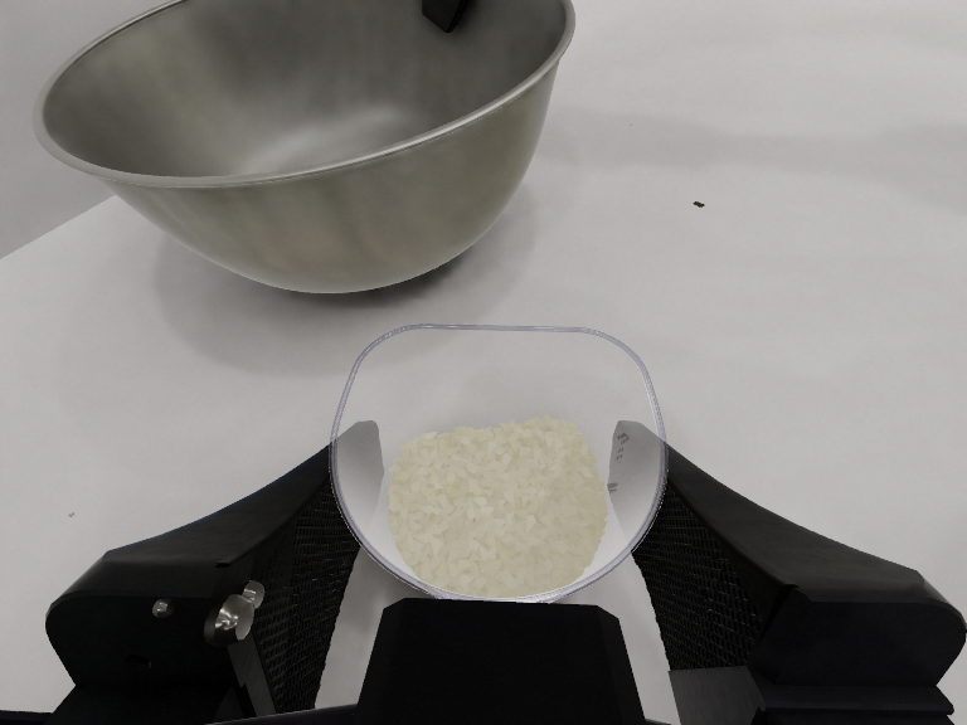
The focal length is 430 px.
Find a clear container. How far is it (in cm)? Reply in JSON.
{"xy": [608, 389], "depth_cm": 11.4}
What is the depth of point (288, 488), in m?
0.09
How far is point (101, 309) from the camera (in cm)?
22.6
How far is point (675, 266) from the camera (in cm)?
22.8
